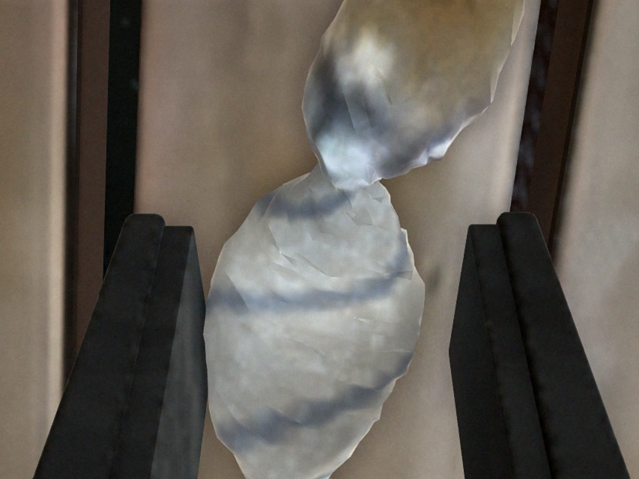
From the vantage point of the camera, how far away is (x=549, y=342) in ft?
0.248

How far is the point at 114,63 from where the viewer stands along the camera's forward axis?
411 millimetres

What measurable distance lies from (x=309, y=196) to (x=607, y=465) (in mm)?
40

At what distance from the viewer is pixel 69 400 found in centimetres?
7.2

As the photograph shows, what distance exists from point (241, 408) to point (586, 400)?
1.55 inches

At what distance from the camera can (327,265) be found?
86 millimetres

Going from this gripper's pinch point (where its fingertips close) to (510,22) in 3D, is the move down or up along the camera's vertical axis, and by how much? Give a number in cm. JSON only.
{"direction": "up", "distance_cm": 2.7}

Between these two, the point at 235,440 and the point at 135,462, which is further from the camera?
the point at 235,440

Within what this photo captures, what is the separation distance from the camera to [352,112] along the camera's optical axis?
7.8 centimetres

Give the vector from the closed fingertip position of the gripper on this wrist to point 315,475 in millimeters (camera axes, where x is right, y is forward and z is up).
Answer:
(-2, 1, -21)

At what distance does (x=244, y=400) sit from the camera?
0.308 ft

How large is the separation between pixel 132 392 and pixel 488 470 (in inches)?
1.31

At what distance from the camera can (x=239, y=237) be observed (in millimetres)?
93

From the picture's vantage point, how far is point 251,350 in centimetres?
9.2

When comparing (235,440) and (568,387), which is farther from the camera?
(235,440)

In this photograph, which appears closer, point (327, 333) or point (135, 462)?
point (135, 462)

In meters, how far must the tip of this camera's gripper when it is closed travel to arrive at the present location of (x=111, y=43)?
0.351

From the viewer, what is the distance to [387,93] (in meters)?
0.078

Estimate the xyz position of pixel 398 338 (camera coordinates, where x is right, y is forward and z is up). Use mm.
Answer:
(9, 93, -11)

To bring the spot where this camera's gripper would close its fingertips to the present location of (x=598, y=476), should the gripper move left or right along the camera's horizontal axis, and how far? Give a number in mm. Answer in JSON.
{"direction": "right", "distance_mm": 21}

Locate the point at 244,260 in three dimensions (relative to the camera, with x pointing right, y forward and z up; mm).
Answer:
(-8, 91, -2)

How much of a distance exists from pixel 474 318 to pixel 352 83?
27 millimetres

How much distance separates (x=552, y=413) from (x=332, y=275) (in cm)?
2.7

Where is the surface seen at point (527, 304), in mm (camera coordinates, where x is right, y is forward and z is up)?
(20, 79, -6)
